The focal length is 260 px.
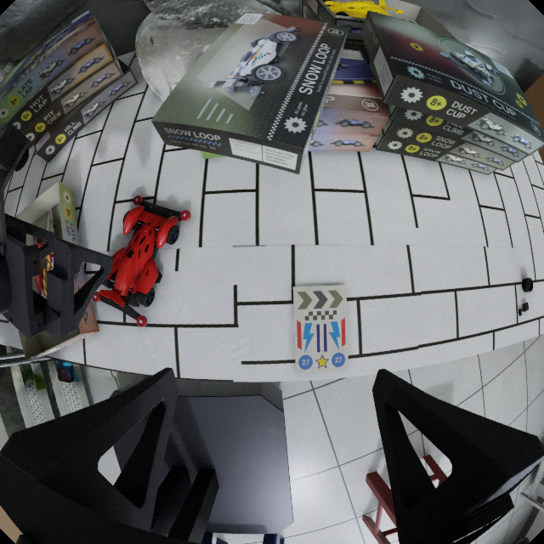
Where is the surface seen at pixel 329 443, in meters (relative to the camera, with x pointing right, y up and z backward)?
(0.234, -0.697, -0.871)

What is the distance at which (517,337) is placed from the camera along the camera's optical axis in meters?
0.274

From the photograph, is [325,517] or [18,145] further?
[325,517]

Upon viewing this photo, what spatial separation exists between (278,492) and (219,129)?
3.065ft

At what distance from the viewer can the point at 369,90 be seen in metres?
0.235

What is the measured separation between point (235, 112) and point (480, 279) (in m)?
0.377

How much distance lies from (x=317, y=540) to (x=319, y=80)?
165.2 cm

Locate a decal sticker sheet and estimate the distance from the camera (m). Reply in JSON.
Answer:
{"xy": [316, 338], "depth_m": 0.279}

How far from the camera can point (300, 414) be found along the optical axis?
893 mm

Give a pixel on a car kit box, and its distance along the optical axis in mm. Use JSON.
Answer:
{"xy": [317, 144], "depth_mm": 296}

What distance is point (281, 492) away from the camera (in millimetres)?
617

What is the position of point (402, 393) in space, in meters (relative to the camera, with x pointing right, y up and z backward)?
(0.047, -0.044, -0.077)

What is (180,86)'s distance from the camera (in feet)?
0.622

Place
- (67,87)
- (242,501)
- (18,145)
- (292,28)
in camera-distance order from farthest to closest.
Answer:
1. (242,501)
2. (67,87)
3. (292,28)
4. (18,145)

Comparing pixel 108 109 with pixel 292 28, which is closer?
pixel 292 28

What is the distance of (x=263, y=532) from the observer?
1.921 ft

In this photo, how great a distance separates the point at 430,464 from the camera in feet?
2.531

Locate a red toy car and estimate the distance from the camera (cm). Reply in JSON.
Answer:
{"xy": [136, 268], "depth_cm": 26.9}

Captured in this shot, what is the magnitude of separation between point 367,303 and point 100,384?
117.5 cm

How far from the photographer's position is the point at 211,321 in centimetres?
28.5
